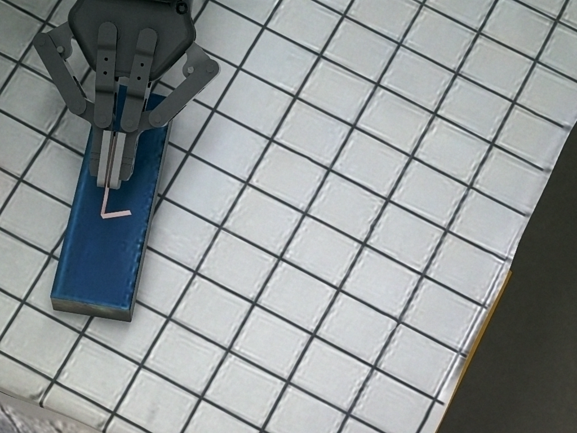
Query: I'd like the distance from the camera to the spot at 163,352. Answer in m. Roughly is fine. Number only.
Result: 1.14
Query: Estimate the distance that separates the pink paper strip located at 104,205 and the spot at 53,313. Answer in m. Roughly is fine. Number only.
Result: 0.09
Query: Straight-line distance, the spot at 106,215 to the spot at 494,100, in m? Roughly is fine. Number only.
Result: 0.31
